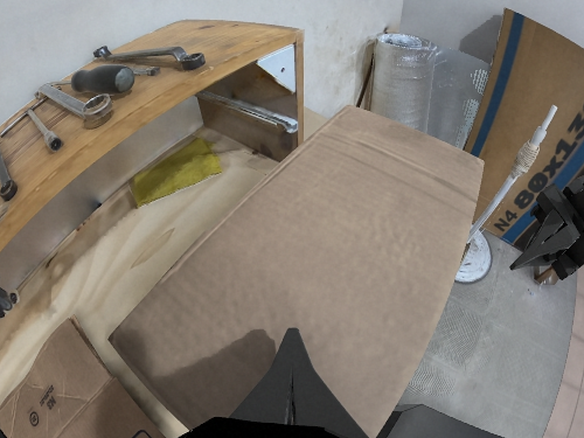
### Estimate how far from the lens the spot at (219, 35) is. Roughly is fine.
About 0.33 m.

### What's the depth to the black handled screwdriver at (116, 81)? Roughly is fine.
0.21 m.

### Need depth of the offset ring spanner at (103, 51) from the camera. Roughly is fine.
0.32 m.

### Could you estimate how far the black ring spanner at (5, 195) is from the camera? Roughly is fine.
Roughly 0.14 m from the viewpoint.

